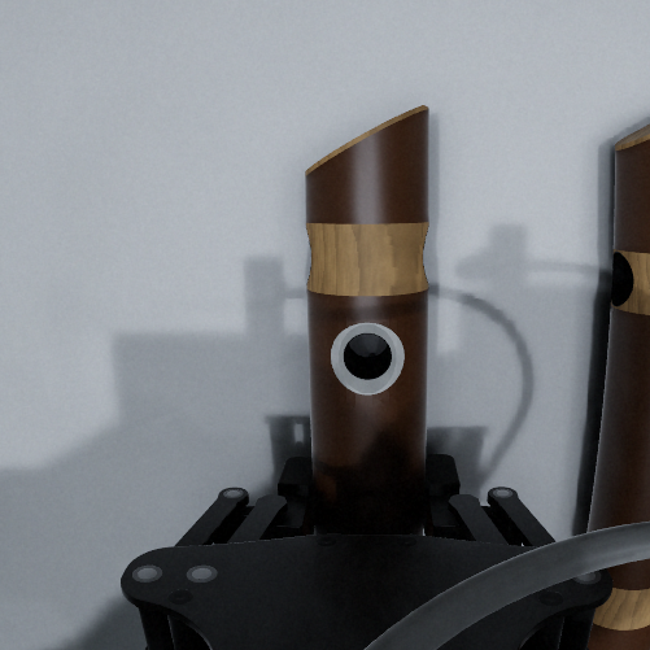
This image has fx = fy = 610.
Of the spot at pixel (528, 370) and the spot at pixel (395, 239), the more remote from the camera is the spot at pixel (528, 370).
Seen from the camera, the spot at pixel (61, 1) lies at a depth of 163 mm.
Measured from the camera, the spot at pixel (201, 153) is 169 mm away.
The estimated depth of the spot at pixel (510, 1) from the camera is 153 mm.
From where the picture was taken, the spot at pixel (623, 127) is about 157 mm away.
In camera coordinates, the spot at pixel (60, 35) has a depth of 165 mm.
